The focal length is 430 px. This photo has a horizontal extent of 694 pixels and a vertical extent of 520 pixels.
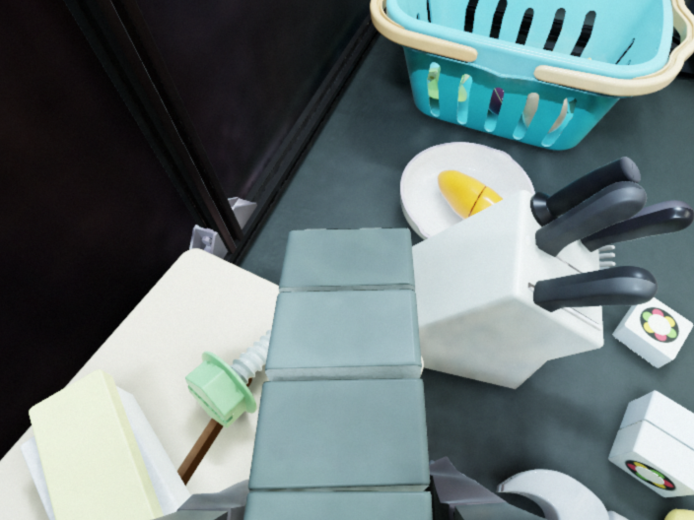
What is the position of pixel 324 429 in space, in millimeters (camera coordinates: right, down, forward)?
(-4, 36, 98)

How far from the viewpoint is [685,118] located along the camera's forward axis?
43.5 cm

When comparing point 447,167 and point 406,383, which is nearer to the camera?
point 406,383

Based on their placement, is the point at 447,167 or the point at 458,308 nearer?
the point at 458,308

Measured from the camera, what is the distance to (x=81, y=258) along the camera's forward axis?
25.5cm

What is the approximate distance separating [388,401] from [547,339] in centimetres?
16.4

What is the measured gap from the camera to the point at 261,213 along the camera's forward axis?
0.390 metres

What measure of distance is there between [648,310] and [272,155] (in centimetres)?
35.6

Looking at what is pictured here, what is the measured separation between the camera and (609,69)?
11.71 inches

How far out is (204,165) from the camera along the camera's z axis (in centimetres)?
29.1

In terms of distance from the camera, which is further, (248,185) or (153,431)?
(248,185)

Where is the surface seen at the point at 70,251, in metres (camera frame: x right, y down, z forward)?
(-0.146, -0.006, 0.247)

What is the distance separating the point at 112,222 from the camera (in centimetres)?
26.7

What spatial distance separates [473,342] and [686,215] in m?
0.131

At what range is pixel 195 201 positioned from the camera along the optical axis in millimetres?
318

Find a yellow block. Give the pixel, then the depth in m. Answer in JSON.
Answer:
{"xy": [103, 464], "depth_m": 0.176}

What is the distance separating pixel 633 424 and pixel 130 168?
350mm

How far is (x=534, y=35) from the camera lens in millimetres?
446

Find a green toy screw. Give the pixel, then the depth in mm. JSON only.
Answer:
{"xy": [211, 379], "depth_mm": 189}
